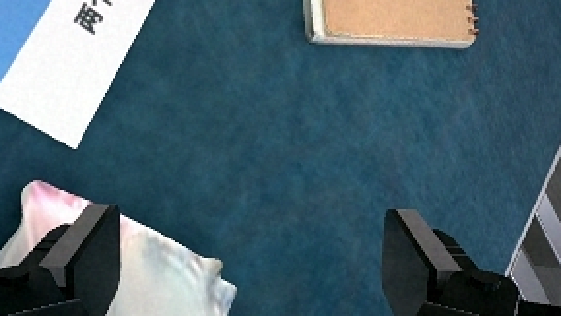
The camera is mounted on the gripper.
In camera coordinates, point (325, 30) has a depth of 312 mm.
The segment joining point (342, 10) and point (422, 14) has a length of 74 mm.
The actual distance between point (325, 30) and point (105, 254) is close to 205 mm.
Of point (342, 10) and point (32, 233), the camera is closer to point (32, 233).
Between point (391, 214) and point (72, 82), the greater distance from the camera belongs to point (72, 82).
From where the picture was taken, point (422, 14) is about 370 mm away.
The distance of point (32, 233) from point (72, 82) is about 62 mm.
